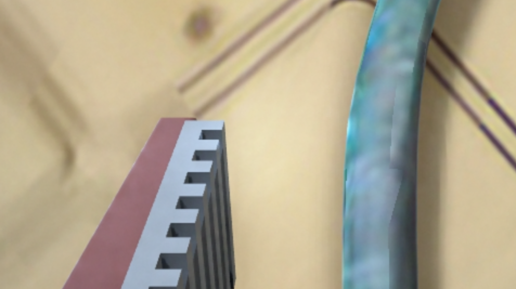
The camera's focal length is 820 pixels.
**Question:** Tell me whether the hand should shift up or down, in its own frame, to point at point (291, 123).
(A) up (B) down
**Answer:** B

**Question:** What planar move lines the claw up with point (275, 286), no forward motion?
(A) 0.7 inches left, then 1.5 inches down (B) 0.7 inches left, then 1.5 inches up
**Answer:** A

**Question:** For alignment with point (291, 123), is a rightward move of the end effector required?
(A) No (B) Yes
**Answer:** A

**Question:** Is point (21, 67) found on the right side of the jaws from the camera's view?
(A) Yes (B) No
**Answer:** B

